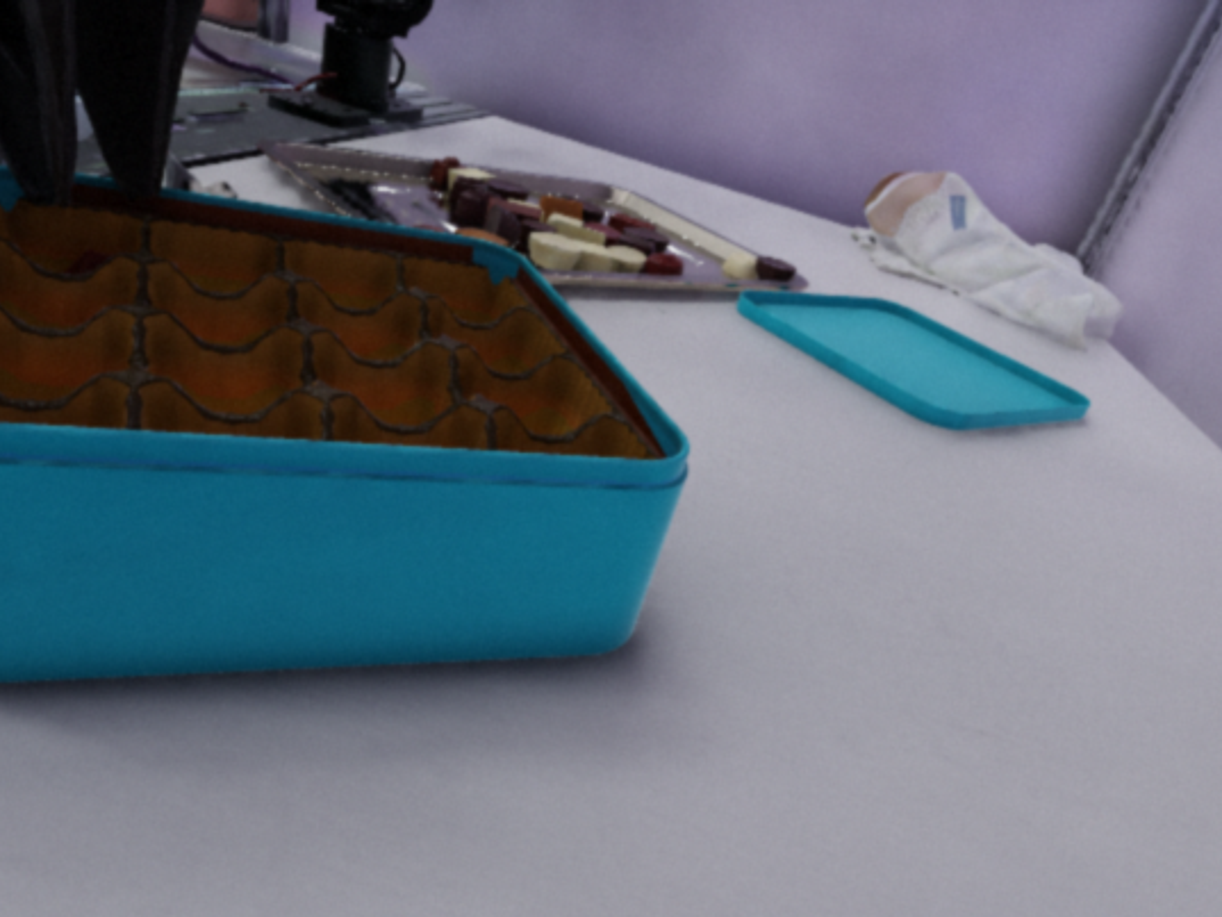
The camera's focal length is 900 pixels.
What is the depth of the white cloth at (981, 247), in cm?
89.4
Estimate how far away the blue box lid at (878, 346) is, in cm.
60.0
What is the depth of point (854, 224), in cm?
109.3
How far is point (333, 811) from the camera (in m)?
0.186
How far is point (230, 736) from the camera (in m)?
0.195
